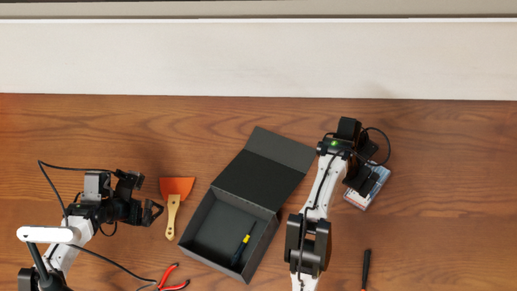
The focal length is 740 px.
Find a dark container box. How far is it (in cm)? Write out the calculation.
Pixel: (212, 240)
Endpoints: (212, 181), (276, 215)
Span in the image = √((276 − 212)² + (215 − 181)²) = 72 px
Actual span ≈ 20.2 cm
Depth = focal length × actual span ÷ span in the image = 740 × 20.2 ÷ 72 = 207.6 cm
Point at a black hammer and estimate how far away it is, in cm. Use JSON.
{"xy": [365, 272], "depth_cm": 189.6}
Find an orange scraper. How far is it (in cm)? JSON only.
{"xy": [178, 189], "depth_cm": 206.9}
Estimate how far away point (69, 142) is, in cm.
219.8
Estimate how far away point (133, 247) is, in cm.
203.3
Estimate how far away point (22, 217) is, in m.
2.119
